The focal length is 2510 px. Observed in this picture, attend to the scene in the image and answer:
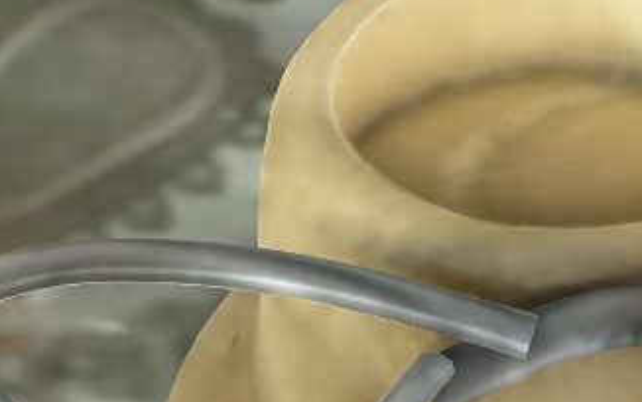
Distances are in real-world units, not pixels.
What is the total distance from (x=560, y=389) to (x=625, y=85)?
0.04 m

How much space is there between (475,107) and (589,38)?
0.045 ft

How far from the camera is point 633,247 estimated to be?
19.9 cm

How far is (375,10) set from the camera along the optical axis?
0.735 ft

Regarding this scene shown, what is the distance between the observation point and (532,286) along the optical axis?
0.20 meters

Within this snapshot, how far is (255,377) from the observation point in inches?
9.10

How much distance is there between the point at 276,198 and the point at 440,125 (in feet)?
0.09

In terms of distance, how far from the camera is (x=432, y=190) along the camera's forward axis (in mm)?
222

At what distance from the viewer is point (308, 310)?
0.21 m

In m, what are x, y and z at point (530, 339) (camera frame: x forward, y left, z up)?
(0.186, -0.015, -0.010)

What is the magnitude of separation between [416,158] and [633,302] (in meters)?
0.04

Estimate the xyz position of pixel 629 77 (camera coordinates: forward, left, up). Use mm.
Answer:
(239, -29, 12)

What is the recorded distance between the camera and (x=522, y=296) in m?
0.20

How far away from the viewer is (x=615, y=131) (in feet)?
0.76

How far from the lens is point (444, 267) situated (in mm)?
198

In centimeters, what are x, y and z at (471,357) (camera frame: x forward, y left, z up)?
(19.0, -1.1, -1.2)

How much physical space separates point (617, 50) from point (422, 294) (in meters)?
0.06

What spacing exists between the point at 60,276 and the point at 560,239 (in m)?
0.04
